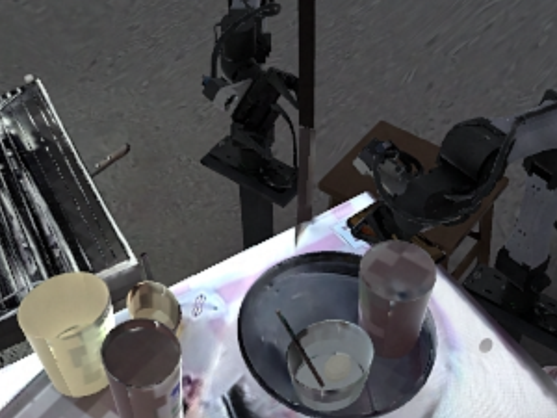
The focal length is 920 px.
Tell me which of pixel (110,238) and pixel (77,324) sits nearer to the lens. pixel (77,324)
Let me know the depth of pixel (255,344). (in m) 1.26 m
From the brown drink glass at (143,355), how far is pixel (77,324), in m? 0.18 m
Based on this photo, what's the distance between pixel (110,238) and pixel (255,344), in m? 0.33 m
